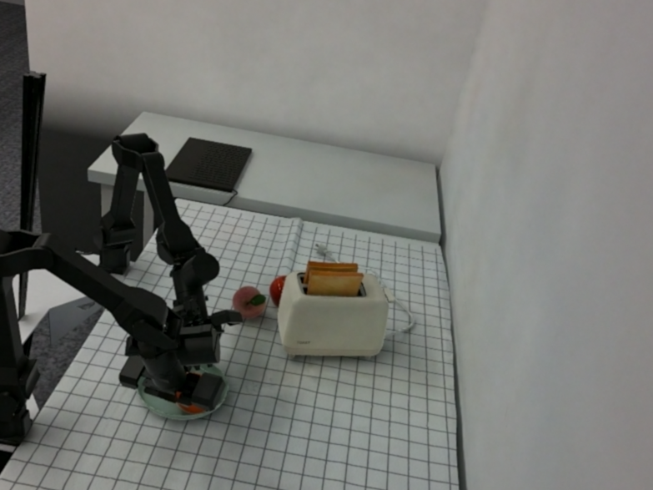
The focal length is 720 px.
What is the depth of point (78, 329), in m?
2.778
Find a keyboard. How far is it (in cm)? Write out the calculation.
Pixel: (213, 174)
Edges: (173, 158), (242, 170)
Span in pixels = sqrt((242 - 173)^2 + (170 - 158)^2) = 70 px
Actual span: about 22.2 cm
Depth = focal length * actual span / span in pixels = 720 * 22.2 / 70 = 228.3 cm
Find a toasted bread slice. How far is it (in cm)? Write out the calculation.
Pixel: (329, 280)
Edges: (308, 282), (360, 284)
Span in pixels = sqrt((360 - 308)^2 + (284 - 282)^2) = 52 px
Actual span: about 11.2 cm
Depth = focal length * actual span / span in pixels = 720 * 11.2 / 52 = 155.1 cm
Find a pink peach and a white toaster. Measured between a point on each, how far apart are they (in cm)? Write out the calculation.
Pink peach: pixel (241, 302), depth: about 165.5 cm
White toaster: pixel (365, 325), depth: about 155.1 cm
Offset in the image plane: about 28.2 cm
Depth offset = 165.5 - 155.1 = 10.4 cm
Distance = sqrt(offset in the image plane^2 + depth offset^2) = sqrt(28.2^2 + 10.4^2) = 30.1 cm
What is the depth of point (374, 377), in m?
1.577
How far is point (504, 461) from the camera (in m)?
1.161
